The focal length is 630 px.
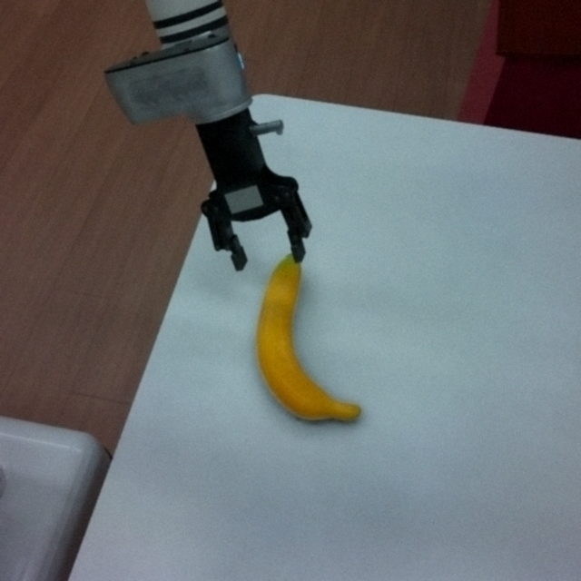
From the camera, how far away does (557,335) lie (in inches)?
26.11

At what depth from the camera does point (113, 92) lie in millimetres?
442

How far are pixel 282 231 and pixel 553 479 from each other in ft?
1.257

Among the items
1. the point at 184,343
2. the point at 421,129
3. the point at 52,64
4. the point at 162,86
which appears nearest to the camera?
the point at 162,86

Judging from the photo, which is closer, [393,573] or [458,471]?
[393,573]

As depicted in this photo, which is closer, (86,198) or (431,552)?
(431,552)

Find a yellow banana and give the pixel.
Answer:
(297, 384)

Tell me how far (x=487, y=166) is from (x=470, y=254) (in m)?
0.142

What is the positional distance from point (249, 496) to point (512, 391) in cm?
27.9

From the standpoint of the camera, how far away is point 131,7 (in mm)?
2180

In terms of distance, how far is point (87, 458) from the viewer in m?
1.050

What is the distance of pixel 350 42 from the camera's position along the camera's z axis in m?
2.083

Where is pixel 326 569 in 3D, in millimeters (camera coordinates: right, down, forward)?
(31, 240, 542)

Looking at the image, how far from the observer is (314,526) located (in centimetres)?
56.0

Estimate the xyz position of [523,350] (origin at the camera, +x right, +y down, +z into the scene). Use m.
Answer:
(0.242, 0.063, 0.654)

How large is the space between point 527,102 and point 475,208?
1.787ft

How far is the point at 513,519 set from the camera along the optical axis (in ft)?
1.850

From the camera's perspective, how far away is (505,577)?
538mm
